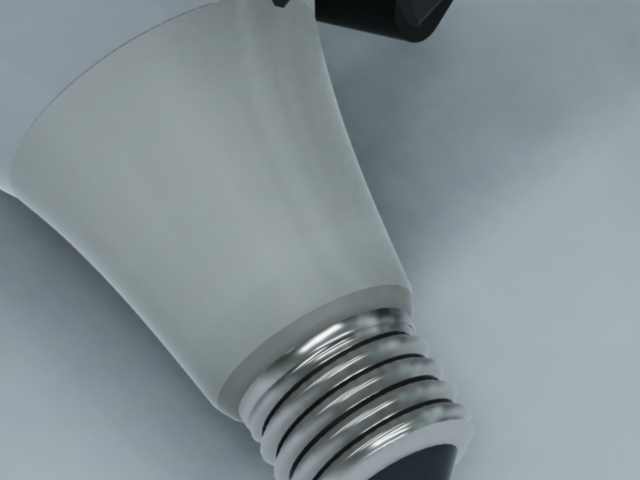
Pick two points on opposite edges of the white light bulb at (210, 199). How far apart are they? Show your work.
Real size ≈ 4.0 cm
Opposite edges: (117, 291), (331, 83)
Apparent size = √((331 − 117)² + (291 − 83)²) = 298 px
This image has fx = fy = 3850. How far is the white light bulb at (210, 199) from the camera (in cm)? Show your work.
Depth = focal length × real size ÷ apparent size = 3850 × 4.0 ÷ 298 = 51.7 cm
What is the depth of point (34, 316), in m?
0.557
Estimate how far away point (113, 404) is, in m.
0.547
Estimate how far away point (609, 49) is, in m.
0.600
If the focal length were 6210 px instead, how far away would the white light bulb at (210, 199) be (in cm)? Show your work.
Depth = focal length × real size ÷ apparent size = 6210 × 4.0 ÷ 298 = 83.4 cm
